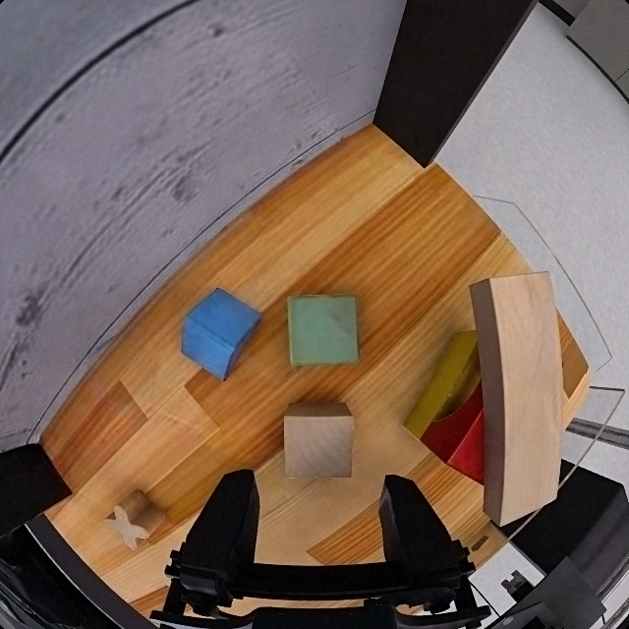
> Is the green block at (316, 341) in excess of 6 cm from the lens?
Yes.
> What is the depth value of the blue block at (213, 316)? Use a full sentence.
The blue block at (213, 316) appears at a camera distance of 14.0 cm.
> Camera distance of the wooden rectangular block at (534, 357)? Use a full sentence.
In this image, the depth of the wooden rectangular block at (534, 357) is roughly 8.1 cm.
> Determine whether the wooden cube at (314, 433) or the red arch at (463, 442) is closer to the camera. Use a full sentence.
Of the wooden cube at (314, 433) and the red arch at (463, 442), the lower depth value goes to the red arch.
> The wooden x-shaped block at (135, 515) further away than point (556, 239)?
No.
> Need the closer of point (134, 448) and point (525, 476) to the camera. Use a full sentence.
The nearer to the camera, of point (134, 448) and point (525, 476), is point (525, 476).
